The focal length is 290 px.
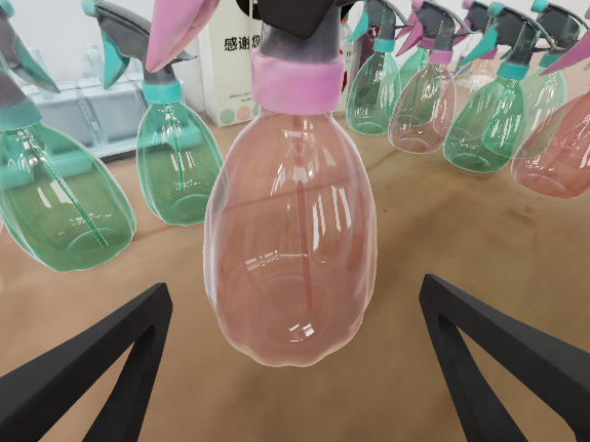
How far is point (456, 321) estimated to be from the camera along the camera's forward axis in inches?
3.64

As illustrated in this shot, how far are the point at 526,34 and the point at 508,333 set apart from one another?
15.52 inches

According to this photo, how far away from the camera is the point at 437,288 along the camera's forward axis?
0.10 meters

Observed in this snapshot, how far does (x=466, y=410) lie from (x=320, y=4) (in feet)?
0.40

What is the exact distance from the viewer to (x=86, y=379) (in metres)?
0.07

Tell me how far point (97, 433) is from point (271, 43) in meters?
0.12

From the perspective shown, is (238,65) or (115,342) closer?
(115,342)

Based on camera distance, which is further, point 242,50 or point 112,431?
point 242,50

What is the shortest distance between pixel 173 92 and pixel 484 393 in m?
0.28

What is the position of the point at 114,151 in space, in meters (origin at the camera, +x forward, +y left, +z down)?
(0.395, 0.246, -0.097)

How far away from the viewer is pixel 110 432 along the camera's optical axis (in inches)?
3.40

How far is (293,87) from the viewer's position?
0.272ft

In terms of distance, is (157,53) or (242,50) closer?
(157,53)

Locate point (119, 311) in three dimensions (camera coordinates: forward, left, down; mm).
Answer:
(88, 52, 26)

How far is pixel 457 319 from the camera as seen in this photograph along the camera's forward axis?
9.2 cm

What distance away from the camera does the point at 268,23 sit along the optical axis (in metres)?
0.07

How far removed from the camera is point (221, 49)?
0.42 metres
